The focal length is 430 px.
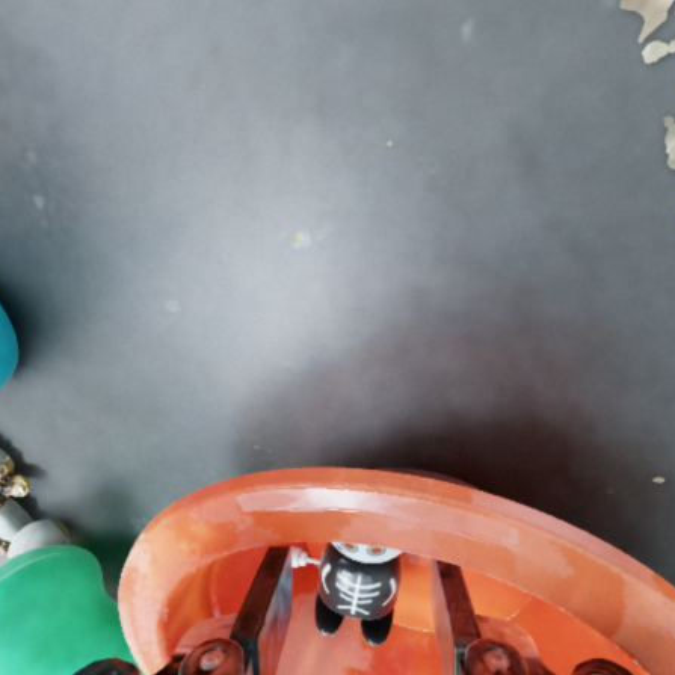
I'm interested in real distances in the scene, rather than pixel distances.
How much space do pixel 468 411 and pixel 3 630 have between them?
18.7cm

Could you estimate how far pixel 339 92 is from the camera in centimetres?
10.1

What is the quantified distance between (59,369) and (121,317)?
0.044 m

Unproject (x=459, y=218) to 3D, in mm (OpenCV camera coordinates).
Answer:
(32, -31, 106)

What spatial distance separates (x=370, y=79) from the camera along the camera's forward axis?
98mm

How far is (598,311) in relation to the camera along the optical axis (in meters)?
0.106

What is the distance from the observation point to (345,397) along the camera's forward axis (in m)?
0.144

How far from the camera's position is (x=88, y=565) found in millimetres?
211

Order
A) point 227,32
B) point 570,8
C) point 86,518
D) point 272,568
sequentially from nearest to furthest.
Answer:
point 570,8 → point 227,32 → point 272,568 → point 86,518

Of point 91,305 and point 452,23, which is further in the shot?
point 91,305

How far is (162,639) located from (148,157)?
0.475 feet

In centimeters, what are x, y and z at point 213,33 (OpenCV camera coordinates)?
(-3.0, -7.5, 10.4)

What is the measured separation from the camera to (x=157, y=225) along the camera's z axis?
135 millimetres

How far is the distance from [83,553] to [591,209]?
0.250 m

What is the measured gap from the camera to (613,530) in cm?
13.7

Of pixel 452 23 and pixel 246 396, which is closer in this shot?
pixel 452 23

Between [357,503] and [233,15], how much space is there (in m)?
0.115

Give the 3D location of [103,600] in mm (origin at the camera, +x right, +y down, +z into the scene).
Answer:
(-108, 122, 220)

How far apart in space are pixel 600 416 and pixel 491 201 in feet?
0.232

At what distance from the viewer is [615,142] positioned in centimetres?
8.8

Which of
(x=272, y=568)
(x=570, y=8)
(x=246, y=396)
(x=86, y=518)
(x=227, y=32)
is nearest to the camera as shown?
(x=570, y=8)

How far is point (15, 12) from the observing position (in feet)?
0.384
